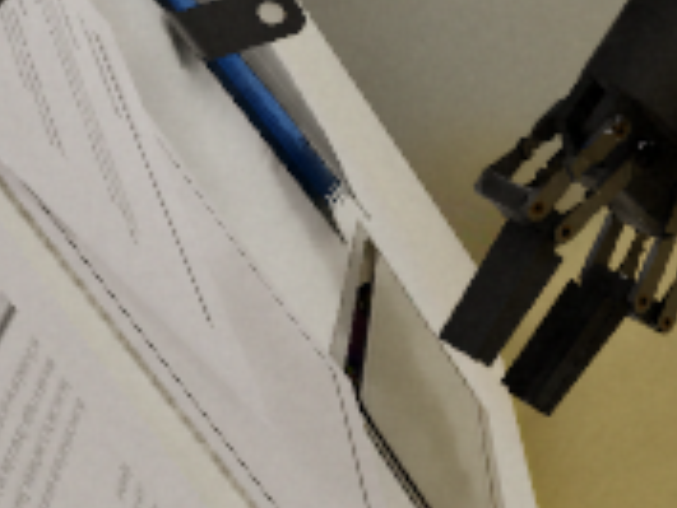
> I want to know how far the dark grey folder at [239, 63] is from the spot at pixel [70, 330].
roughly 489 mm
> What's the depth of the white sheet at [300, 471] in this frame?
roughly 513 mm
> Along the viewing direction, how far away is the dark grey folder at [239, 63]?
roughly 863 mm
